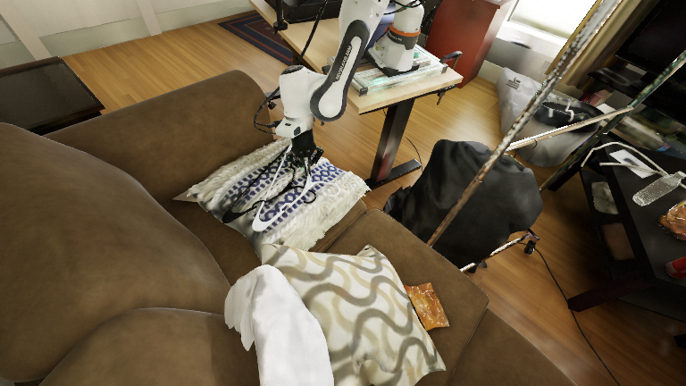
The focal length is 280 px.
does the black coat hanger at (227, 216) sit further than 0.4 meters away from the lens

yes

Need to know the nearer one: the clear water bottle at (647, 196) or the white coat hanger at (255, 226).

the white coat hanger

Which is closer: the white paper card at (625, 155), the silver clothes rack at (566, 64)?

the silver clothes rack

How far does the camera sit from the white cloth at (303, 344), in m?

0.532 meters

